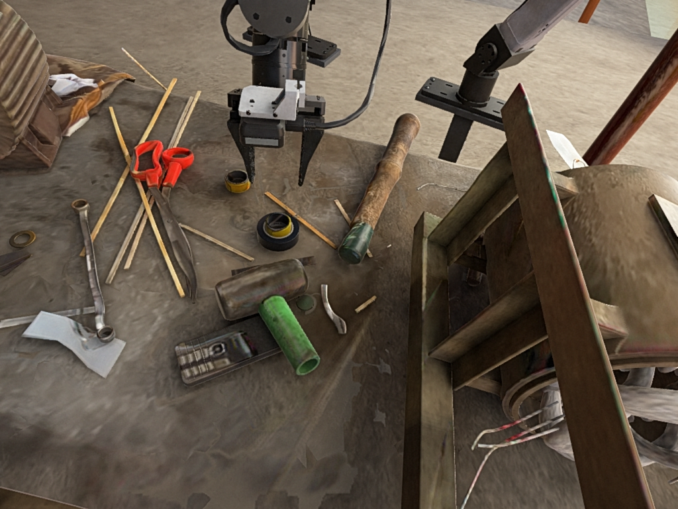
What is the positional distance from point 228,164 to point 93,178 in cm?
19.1

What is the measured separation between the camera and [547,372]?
307 millimetres

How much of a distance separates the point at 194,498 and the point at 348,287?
27.2cm

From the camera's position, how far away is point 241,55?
1407 millimetres

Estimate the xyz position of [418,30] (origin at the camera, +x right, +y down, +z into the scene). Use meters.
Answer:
(0.336, -0.943, 1.689)

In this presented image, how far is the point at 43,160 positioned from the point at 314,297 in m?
0.437

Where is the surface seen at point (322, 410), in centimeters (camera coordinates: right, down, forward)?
(-1.7, 15.9, 41.0)

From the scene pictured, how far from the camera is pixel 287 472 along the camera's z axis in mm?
371

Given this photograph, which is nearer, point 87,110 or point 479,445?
point 479,445

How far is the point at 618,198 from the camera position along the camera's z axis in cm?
35.4

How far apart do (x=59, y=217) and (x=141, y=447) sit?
33.5 centimetres

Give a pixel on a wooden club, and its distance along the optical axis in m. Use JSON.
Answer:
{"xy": [390, 175], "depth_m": 0.599}

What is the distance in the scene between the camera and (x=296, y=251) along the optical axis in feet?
1.766

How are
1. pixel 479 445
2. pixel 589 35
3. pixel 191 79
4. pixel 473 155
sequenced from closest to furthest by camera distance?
pixel 479 445 < pixel 473 155 < pixel 191 79 < pixel 589 35

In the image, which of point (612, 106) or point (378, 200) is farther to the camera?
point (612, 106)

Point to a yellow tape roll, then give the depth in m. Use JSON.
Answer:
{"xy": [234, 172], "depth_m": 0.601}

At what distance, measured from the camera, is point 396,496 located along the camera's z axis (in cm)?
36.6

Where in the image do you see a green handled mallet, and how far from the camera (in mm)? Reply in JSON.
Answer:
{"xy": [261, 297], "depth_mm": 439}

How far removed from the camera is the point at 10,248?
1.615 ft

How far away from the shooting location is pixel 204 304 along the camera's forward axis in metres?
0.473

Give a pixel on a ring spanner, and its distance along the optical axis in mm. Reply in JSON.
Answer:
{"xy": [97, 301], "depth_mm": 442}

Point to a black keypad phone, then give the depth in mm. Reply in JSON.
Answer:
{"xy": [246, 345], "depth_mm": 431}

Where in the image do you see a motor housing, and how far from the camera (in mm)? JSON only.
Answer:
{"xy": [592, 270], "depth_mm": 318}
